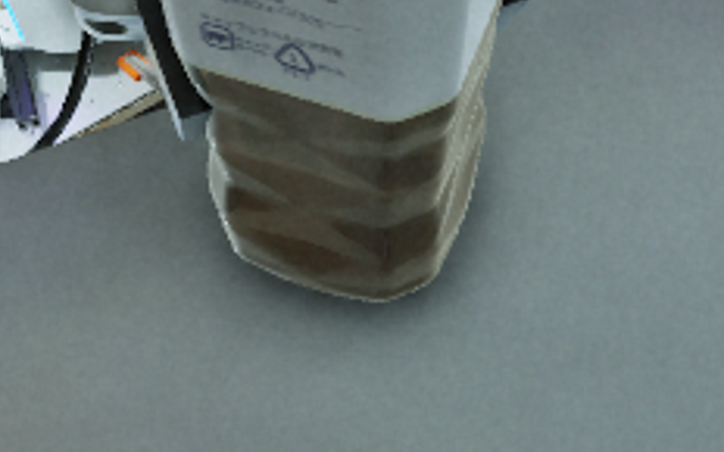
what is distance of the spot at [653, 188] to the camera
Close to 26.5 cm.
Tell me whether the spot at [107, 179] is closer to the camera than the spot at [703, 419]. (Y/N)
N.
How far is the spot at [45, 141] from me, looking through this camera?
41.7 cm from the camera.
